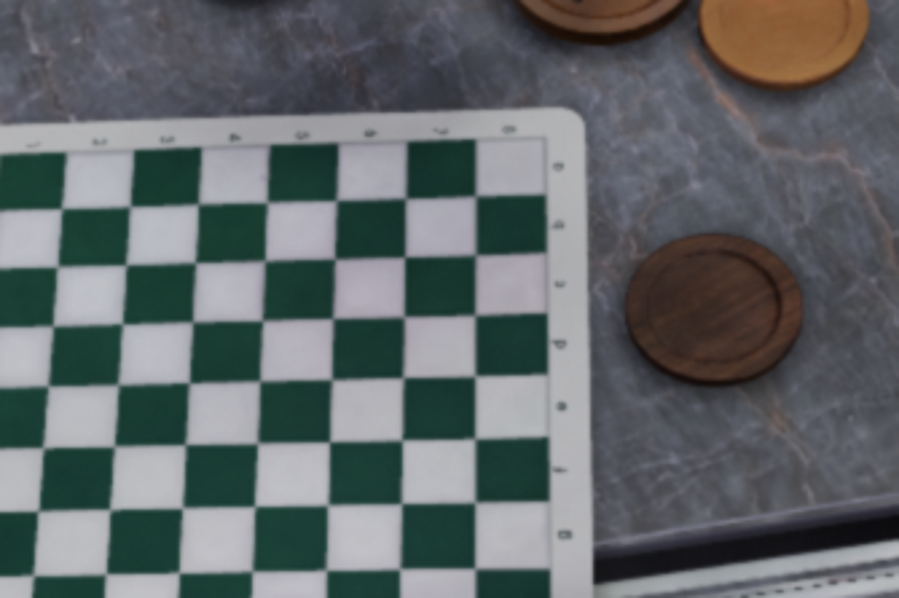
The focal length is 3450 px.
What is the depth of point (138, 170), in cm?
186.7
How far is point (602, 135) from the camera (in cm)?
184.6
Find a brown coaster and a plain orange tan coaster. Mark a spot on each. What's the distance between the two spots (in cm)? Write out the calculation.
Brown coaster: pixel (742, 304), depth: about 177.3 cm
Plain orange tan coaster: pixel (750, 4), depth: about 187.2 cm
Difference in the image plane: about 16.4 cm
Depth difference = 187.2 - 177.3 = 9.9 cm
Distance = sqrt(difference in the image plane^2 + depth difference^2) = sqrt(16.4^2 + 9.9^2) = 19.2 cm
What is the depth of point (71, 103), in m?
1.898
